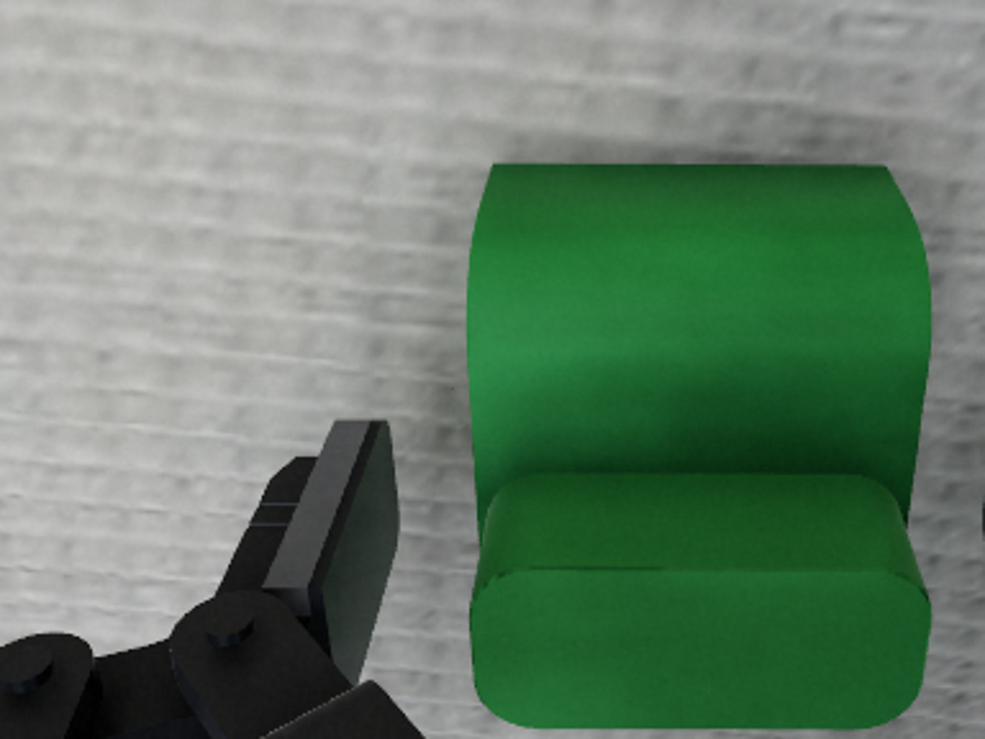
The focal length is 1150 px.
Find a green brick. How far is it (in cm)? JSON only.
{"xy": [611, 434], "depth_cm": 16.1}
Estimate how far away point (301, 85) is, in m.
0.177
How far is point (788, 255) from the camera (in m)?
0.158
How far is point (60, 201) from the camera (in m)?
0.186
